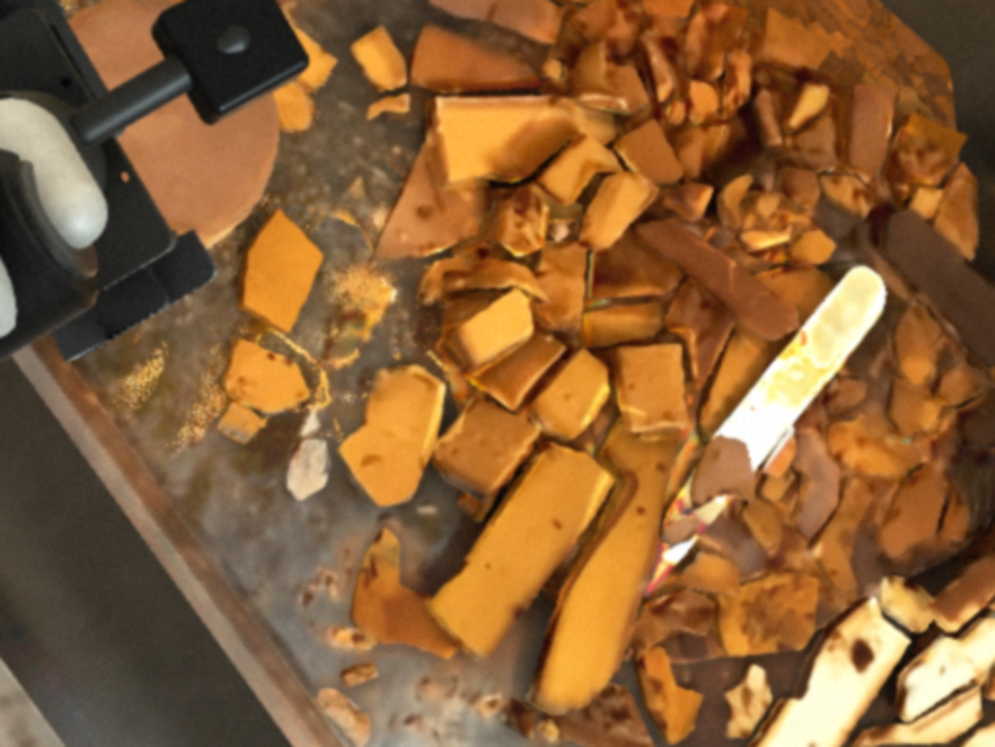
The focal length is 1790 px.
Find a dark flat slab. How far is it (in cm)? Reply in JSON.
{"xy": [982, 313], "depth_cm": 113.9}
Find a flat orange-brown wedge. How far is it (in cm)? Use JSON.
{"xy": [466, 55], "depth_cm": 106.8}
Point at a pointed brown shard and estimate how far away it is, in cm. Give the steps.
Position in the image: (415, 216)
Edge pixels: (393, 204), (468, 238)
Span in pixels = sqrt((468 - 393)**2 + (238 - 204)**2) = 82 px
Actual span ~ 5.0 cm
Distance from the camera = focal length * actual span / span in pixels = 1790 * 5.0 / 82 = 109.1 cm
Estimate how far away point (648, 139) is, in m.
1.06
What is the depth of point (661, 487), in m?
1.03
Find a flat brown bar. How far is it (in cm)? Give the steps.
Position in the image: (679, 249)
Edge pixels: (651, 222), (788, 332)
Span in pixels = sqrt((788 - 651)**2 + (332 - 222)**2) = 176 px
Actual span ~ 10.4 cm
Distance from the camera = focal length * actual span / span in pixels = 1790 * 10.4 / 176 = 105.8 cm
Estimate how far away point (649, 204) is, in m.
1.06
